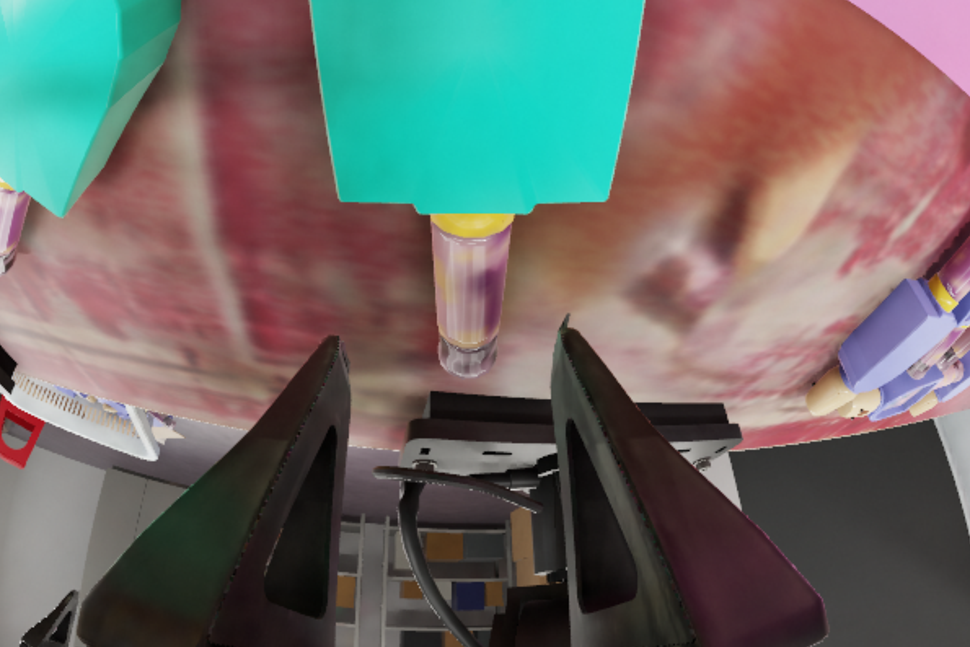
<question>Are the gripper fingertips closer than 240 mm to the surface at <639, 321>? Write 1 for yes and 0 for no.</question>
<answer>1</answer>
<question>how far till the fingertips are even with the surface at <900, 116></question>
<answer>The remaining forward travel before the fingers are even with the surface at <900, 116> is 40 mm.</answer>
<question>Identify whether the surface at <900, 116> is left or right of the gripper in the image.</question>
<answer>Aligning the TCP with the surface at <900, 116> requires a shift to the right.</answer>
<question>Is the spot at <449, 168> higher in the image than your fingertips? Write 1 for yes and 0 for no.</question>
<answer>1.</answer>
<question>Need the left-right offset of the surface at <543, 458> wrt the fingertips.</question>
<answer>Lining my fingers up with the surface at <543, 458> takes a sideways move of 45 mm right.</answer>
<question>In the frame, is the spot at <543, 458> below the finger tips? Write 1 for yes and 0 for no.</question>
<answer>1.</answer>
